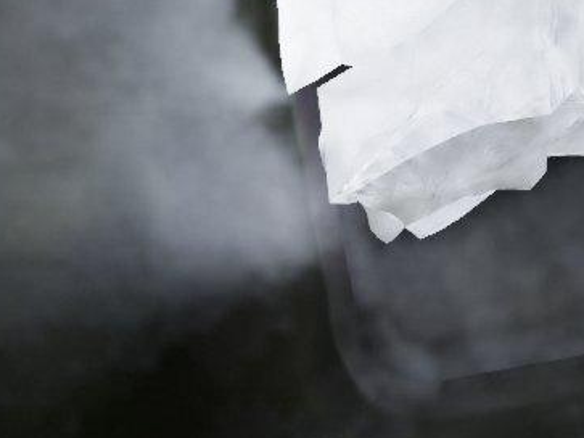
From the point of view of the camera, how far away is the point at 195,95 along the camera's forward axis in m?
0.071

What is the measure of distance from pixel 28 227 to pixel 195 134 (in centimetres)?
3.2

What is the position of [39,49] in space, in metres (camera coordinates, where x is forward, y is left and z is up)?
(0.047, 0.027, 0.019)

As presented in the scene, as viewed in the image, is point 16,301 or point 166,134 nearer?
point 16,301

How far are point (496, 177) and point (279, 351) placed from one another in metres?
0.067

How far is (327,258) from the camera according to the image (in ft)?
0.363

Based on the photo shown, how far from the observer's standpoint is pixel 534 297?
9.7cm

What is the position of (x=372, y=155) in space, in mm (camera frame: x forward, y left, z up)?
(65, -15, 12)

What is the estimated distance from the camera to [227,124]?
7.9cm

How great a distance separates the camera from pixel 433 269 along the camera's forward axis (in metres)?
0.109

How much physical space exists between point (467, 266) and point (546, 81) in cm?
5.6

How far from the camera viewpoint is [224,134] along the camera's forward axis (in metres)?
0.077

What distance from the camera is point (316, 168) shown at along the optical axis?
0.386ft

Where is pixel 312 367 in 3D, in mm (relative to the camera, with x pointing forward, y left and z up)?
(87, -6, -33)

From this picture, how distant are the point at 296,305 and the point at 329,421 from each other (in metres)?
0.024

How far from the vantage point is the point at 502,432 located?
7.4cm

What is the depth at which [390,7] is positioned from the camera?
0.100 meters

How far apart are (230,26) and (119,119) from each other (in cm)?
4.8

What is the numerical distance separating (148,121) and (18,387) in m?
0.035
